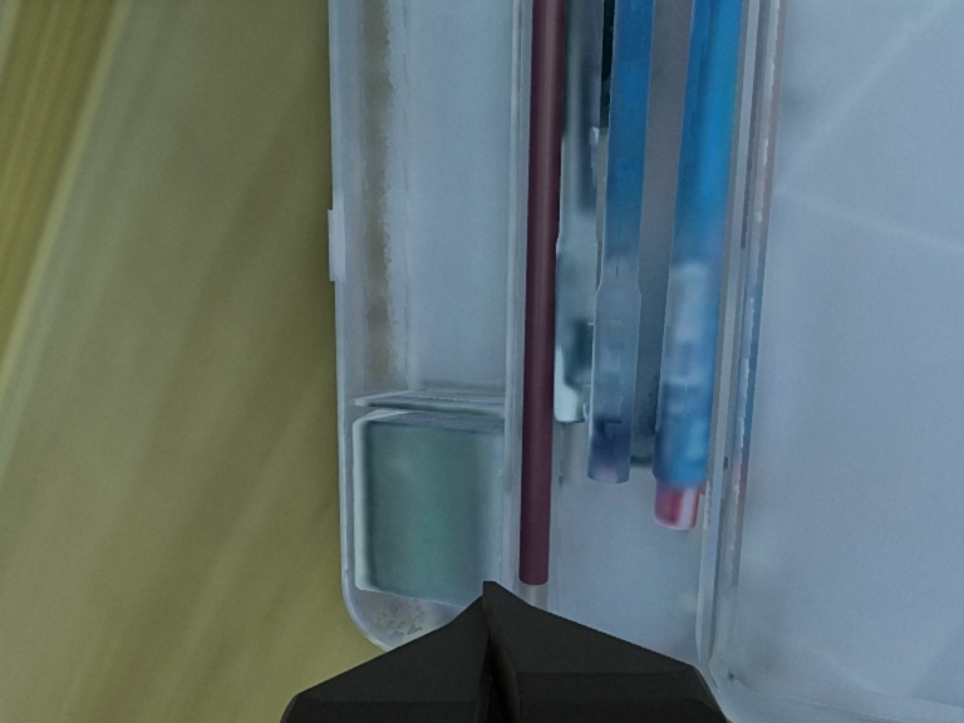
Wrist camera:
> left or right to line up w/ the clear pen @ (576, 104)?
Right
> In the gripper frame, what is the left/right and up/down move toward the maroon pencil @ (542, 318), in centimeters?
1.2 cm right; 6.4 cm up
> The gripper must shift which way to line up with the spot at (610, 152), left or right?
Right
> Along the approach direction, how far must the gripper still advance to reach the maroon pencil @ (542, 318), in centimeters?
1.4 cm
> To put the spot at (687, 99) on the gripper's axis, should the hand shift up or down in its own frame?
Up
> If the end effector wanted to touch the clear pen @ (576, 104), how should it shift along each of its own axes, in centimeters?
1.9 cm right; 10.9 cm up; 1.1 cm forward
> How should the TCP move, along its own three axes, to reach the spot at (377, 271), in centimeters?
2.8 cm left; 7.5 cm up; 3.2 cm forward
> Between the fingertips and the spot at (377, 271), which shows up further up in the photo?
The spot at (377, 271)
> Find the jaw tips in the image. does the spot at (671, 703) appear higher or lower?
Lower
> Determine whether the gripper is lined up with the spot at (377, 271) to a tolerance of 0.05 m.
No
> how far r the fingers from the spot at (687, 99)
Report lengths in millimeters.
116 mm
